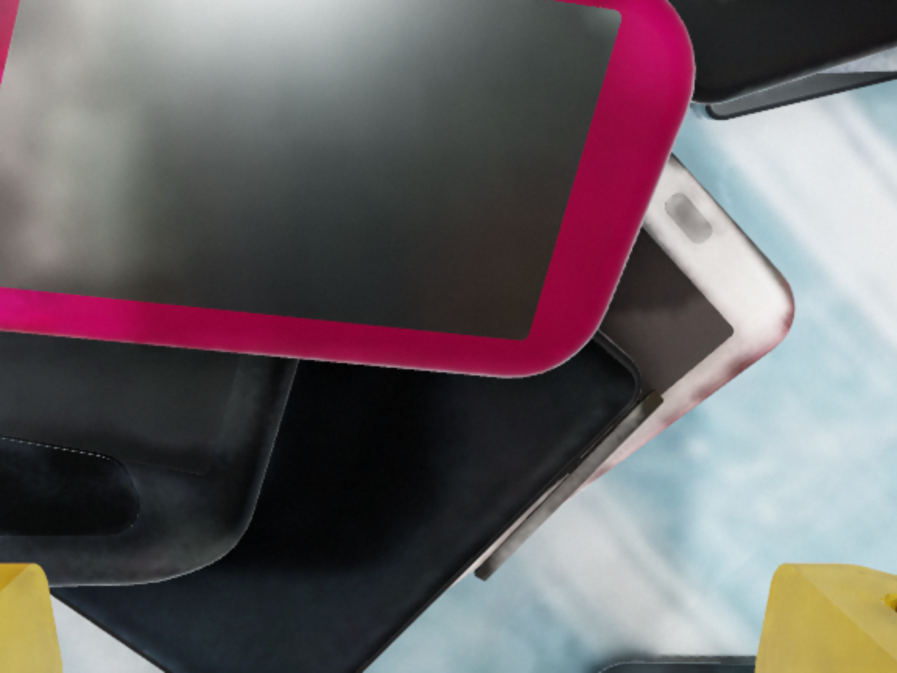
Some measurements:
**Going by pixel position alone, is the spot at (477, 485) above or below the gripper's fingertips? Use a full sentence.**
In the picture, the spot at (477, 485) is above the gripper's fingertips.

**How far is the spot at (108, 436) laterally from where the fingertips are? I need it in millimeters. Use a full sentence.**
The lateral move that lines the hand up with the spot at (108, 436) is 40 mm left.

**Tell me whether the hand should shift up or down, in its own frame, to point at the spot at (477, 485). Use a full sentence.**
To aim directly at the spot at (477, 485), the end effector must shift, in its own frame, down.

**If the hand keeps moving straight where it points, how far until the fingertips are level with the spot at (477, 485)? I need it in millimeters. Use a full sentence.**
The forward distance from the fingertips along the tool axis to the spot at (477, 485) is 74 mm.

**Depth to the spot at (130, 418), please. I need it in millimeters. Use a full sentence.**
In this image, the depth of the spot at (130, 418) is roughly 158 mm.

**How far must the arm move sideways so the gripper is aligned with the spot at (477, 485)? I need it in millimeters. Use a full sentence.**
Seen from the wrist camera, the spot at (477, 485) is offset from the fingertips by 11 mm right.

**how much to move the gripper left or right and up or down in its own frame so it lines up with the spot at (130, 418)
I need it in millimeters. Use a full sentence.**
Aligning the claw with the spot at (130, 418) in the tool frame takes 37 mm left and 24 mm down.

